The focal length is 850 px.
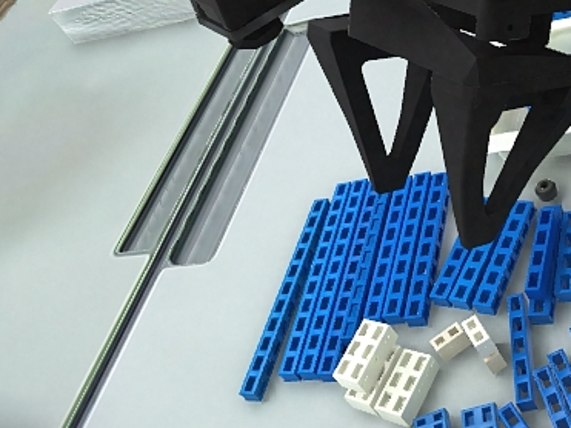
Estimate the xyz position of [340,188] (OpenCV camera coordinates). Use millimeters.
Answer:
(33, -15, 510)

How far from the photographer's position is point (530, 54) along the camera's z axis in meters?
0.277

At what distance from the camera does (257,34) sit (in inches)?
10.19

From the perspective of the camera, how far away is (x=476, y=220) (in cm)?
31.0

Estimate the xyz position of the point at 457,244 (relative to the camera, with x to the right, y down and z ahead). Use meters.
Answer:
(0.087, 0.015, 0.429)

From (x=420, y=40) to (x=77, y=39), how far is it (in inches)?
26.67

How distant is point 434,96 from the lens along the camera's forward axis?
0.276 meters

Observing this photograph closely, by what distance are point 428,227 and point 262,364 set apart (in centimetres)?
11.1

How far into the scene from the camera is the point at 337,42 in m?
0.322

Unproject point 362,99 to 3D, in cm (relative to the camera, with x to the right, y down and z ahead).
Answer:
(3.1, -4.6, 33.8)

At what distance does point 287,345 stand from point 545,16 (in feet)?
0.728

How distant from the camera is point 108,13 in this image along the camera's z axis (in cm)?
83.7

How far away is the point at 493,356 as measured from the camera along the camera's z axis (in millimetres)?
372

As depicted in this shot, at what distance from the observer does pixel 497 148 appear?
429 millimetres

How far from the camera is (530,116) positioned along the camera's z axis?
306 millimetres

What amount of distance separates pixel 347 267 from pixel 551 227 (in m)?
0.115
